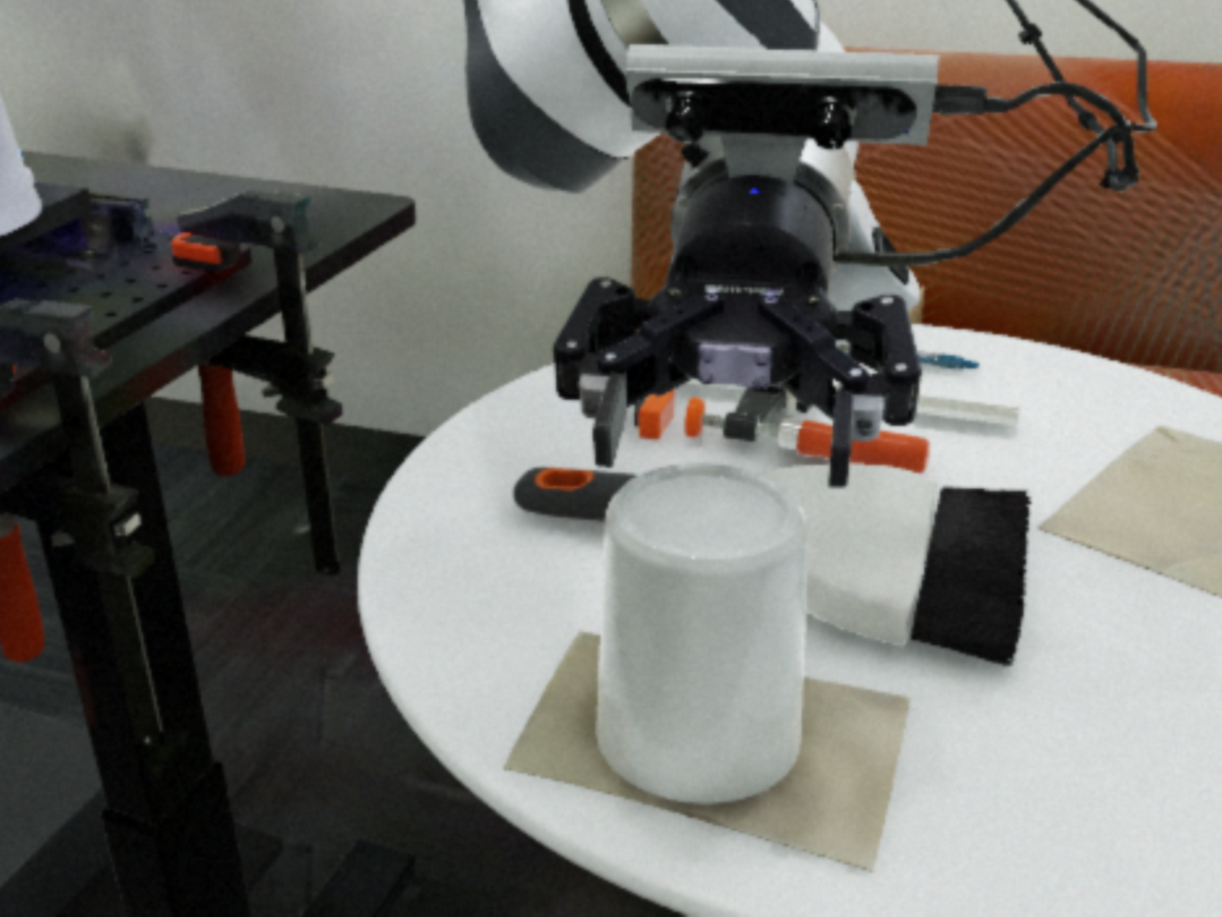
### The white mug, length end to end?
6 inches

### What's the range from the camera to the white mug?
21 inches

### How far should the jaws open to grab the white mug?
3 inches

